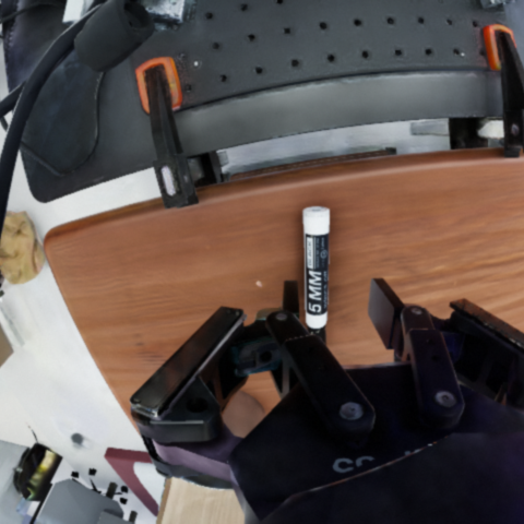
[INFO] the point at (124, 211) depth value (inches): 9
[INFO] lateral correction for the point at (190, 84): left
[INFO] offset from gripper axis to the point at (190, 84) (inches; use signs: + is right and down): [-4, -5]
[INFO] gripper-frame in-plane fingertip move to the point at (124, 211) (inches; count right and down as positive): [-6, -1]
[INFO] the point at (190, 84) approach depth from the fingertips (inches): 3
